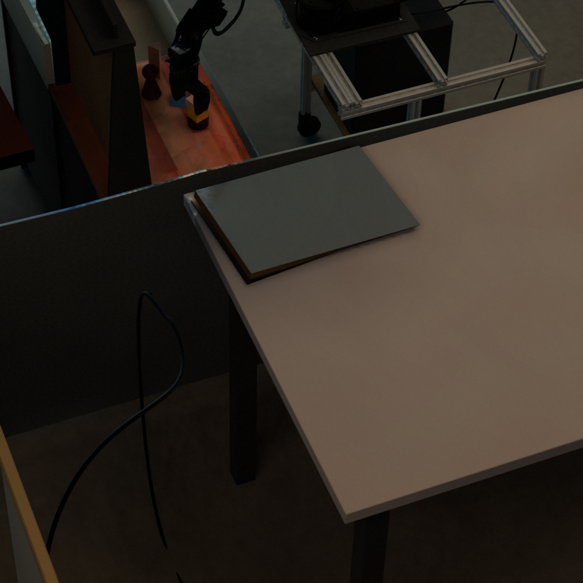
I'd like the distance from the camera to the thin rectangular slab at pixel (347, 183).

It's about 10.3ft away.

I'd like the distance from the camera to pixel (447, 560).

It's about 11.5ft away.

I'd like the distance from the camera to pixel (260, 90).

It's about 14.3ft away.

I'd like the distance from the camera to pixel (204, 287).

It's about 11.4ft away.

